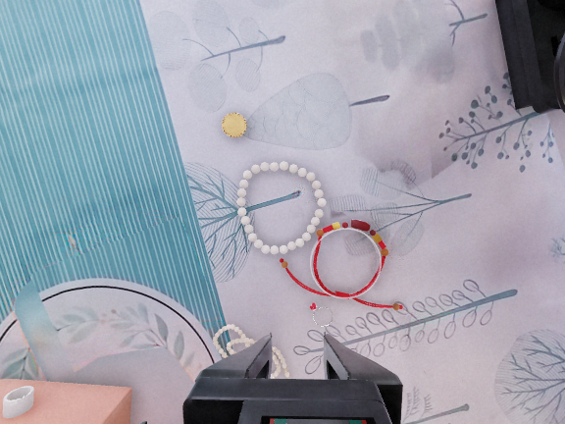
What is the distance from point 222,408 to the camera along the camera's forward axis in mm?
83

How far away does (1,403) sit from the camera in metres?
0.199

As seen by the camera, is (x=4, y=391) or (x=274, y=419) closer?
(x=274, y=419)

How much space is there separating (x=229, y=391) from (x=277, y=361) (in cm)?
14.3

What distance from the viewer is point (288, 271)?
0.678ft

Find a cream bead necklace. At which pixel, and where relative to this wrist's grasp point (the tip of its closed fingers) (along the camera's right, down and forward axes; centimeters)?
(232,341), offset (-5.2, 2.2, 4.8)

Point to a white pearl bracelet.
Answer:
[307,237]

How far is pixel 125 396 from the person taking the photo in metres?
0.211

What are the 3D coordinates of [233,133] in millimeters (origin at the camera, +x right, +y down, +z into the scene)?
(-38, -62, 200)

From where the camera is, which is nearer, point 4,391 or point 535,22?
point 535,22

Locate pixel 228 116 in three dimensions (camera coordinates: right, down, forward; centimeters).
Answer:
(-4.2, -7.6, 19.9)

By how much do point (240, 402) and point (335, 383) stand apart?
33mm

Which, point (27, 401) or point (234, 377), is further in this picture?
point (27, 401)

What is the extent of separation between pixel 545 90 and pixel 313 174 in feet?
0.590

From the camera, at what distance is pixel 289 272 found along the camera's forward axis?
0.678 ft

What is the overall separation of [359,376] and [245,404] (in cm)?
4.3

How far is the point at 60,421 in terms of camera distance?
0.186 metres

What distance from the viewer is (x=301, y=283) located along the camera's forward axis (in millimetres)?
207

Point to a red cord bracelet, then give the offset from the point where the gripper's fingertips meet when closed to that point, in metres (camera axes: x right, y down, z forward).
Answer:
(363,226), offset (0.054, -0.077, 0.028)

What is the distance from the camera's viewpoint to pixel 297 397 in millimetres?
82
